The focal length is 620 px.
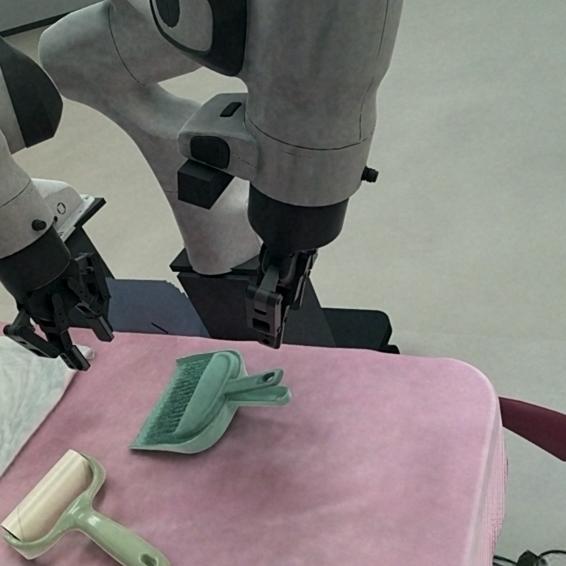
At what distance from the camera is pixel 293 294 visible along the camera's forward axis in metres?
0.50

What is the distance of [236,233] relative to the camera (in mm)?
908

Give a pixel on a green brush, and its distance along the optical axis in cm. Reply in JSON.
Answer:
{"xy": [213, 382], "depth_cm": 70.1}

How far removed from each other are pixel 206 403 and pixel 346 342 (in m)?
0.91

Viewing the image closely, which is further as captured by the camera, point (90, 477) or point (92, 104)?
point (92, 104)

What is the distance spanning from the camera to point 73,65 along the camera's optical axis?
30.22 inches

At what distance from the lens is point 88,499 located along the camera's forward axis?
635 mm

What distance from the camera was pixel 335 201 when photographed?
1.383 ft

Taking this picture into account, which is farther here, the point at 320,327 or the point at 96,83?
the point at 320,327

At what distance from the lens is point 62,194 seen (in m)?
1.24

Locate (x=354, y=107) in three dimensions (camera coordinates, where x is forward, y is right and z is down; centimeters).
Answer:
(37.6, 4.4, -10.7)

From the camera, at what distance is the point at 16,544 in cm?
62.0

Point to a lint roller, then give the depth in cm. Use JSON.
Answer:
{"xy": [122, 539], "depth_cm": 58.6}

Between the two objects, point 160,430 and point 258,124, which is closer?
point 258,124

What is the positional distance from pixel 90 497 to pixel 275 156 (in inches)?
17.05

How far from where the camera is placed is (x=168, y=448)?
684mm

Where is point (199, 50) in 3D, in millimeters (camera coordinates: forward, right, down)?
(388, -52, -145)

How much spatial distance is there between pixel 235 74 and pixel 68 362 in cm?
43.6

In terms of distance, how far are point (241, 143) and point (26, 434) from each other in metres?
0.57
